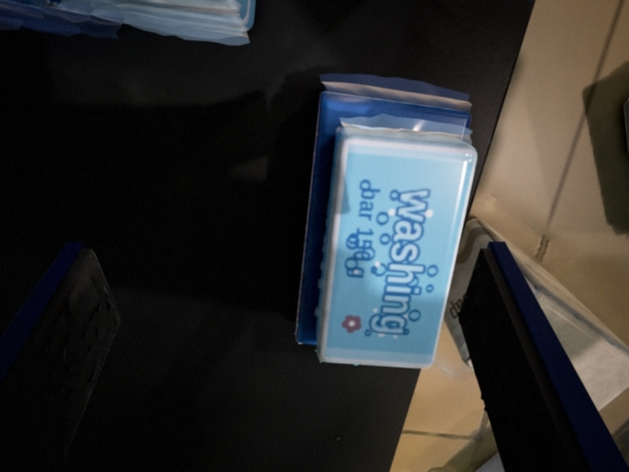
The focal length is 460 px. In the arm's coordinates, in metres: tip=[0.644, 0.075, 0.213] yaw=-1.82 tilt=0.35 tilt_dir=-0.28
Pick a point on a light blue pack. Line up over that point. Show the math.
Light blue pack: pixel (401, 233)
Going straight down, the gripper lands at: (298, 174)
Error right in the picture ≈ 0.040 m
Error up in the picture ≈ -0.010 m
Picture right, in the arm's axes = (cos(yaw), sin(yaw)) = (cos(-1.82), sin(-1.82)) = (-0.247, -0.969)
Picture up, in the arm's axes = (-sin(yaw), cos(yaw)) = (0.969, -0.247)
Move = error right × picture right + error up × picture up = 0.040 × (-0.247, -0.969) + (-0.010) × (0.969, -0.247) = (-0.020, -0.036) m
Goal = tip + move = (0.644, 0.075) + (-0.020, -0.036) = (0.624, 0.039) m
Distance to move = √((-0.020)² + (-0.036)²) = 0.041 m
Already lined up (within 0.02 m)? 0.041 ≥ 0.02, so no
